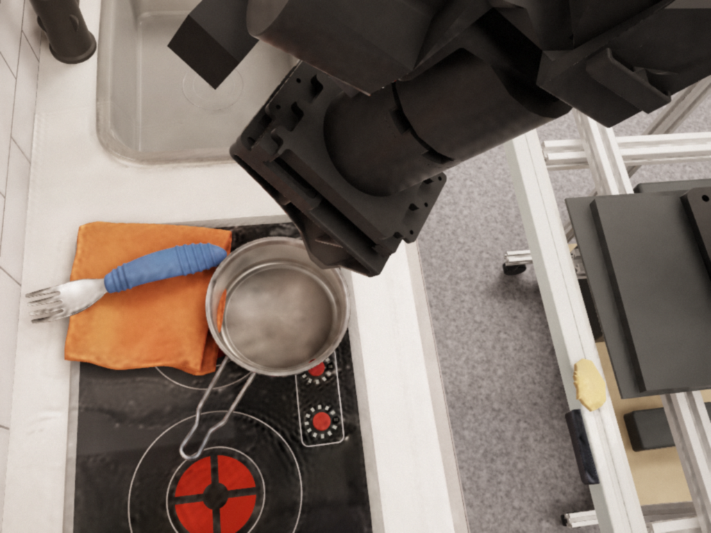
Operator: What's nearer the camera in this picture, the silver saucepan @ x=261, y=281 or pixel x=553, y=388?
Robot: The silver saucepan @ x=261, y=281.
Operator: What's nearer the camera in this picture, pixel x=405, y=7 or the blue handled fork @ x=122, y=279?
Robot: Pixel x=405, y=7.
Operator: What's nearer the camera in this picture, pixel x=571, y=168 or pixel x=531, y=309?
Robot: Pixel x=571, y=168.
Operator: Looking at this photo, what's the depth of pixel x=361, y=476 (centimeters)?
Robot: 41.0 cm.
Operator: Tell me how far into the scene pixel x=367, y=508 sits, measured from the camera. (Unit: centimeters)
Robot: 40.3 cm.
